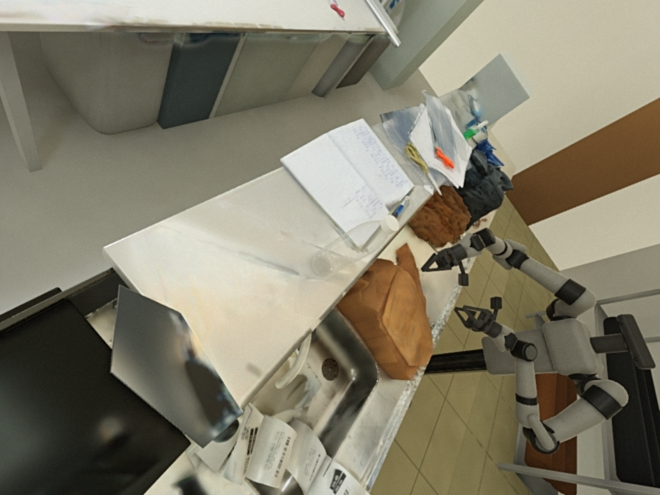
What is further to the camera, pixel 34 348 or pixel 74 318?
pixel 74 318

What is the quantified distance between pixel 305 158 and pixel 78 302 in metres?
0.534

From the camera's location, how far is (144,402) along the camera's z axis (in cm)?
44.7

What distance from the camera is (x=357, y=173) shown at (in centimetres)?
84.8

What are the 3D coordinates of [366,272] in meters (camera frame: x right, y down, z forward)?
(0.113, 0.079, 0.922)

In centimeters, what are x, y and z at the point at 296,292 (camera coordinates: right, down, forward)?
(-6.7, 9.0, 59.7)

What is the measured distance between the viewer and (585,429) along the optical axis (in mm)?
960

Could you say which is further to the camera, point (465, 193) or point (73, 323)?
point (465, 193)

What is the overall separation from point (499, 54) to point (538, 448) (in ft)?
5.718

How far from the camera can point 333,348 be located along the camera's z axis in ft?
3.242

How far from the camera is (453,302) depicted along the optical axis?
1287 mm

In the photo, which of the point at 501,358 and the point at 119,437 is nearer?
the point at 119,437

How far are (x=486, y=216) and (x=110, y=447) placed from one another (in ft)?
6.477

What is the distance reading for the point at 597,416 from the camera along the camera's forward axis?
0.950 m

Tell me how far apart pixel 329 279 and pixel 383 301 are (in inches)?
12.04

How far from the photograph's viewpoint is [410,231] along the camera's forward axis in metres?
1.321

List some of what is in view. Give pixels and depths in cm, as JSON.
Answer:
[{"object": "open white notebook", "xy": [358, 164], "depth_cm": 86.5}, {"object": "white pattern sheet", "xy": [421, 127], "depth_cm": 121.6}, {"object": "clear plastic bottle", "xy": [344, 254], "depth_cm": 55.8}]

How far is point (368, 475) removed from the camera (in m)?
0.780
